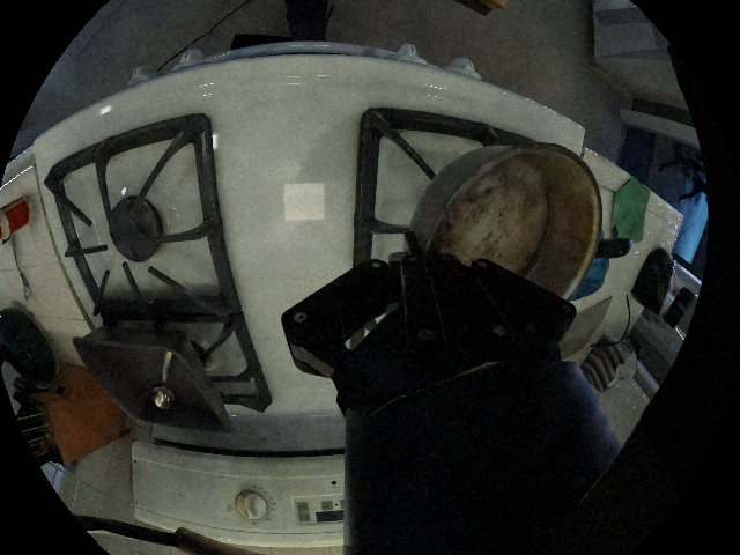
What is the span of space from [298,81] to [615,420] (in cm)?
109.4

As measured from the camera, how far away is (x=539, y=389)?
0.123 ft

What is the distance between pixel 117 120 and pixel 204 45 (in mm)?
1046

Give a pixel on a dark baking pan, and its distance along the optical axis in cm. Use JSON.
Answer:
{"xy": [124, 368], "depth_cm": 28.4}

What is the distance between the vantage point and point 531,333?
0.086 meters

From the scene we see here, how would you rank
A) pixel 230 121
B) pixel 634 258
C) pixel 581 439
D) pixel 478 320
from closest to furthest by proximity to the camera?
pixel 581 439 < pixel 478 320 < pixel 230 121 < pixel 634 258

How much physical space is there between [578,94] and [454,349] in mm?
1925

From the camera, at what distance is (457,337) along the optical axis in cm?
8.5

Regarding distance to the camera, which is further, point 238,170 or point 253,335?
point 253,335

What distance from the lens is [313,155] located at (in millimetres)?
225

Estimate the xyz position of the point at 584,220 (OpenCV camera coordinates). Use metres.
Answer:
(0.174, -0.046, 0.160)

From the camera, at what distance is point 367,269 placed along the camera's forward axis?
0.120 m

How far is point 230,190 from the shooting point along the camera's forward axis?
0.738ft

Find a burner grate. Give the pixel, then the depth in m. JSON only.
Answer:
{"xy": [190, 302], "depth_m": 0.278}

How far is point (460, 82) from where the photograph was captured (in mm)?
199

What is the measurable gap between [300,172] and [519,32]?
153.4cm

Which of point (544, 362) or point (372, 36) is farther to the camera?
point (372, 36)

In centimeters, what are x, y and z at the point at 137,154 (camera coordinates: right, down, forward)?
(-24.8, -13.1, 17.8)

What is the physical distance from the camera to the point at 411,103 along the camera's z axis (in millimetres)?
211
